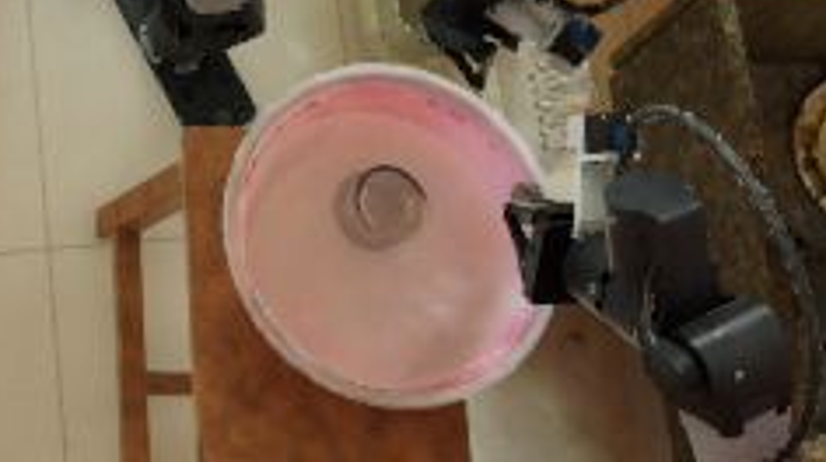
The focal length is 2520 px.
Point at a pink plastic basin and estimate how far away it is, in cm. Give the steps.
Pixel: (337, 320)
Opposite edges: (388, 63), (388, 409)
Size in the image = 409 - 63 = 346 px
Actual size: about 27.3 cm
Depth = focal length * actual size / size in the image = 2520 * 27.3 / 346 = 198.8 cm
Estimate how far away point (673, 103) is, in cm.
230.6
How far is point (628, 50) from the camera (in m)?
2.407
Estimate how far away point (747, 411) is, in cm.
169.8
